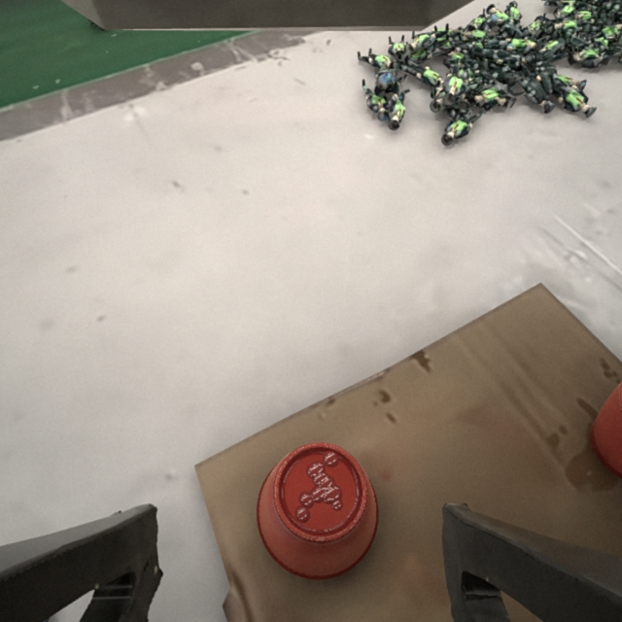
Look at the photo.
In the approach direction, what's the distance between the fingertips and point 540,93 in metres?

0.184 m more.

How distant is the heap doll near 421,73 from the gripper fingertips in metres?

About 0.273 m from the heap doll near 421,73.

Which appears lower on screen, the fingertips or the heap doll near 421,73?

In the image, the fingertips appear lower than the heap doll near 421,73.

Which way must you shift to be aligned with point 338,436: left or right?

Right, judging by the image.

